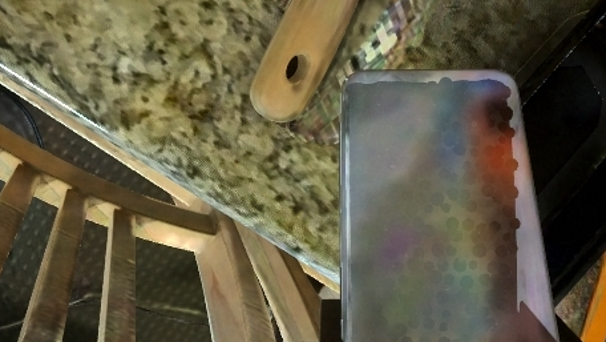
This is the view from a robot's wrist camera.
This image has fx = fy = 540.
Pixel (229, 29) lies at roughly 11.2 in from the camera.
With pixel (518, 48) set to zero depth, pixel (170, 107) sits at -2.5 in.
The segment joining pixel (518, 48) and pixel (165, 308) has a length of 47.3 in.
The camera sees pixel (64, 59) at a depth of 10.3 in.
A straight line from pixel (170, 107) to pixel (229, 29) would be 2.0 in long.
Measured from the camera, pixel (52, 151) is 45.9 in away.
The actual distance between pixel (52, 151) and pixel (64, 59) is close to 39.3 in.
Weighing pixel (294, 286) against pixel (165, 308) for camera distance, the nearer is pixel (294, 286).
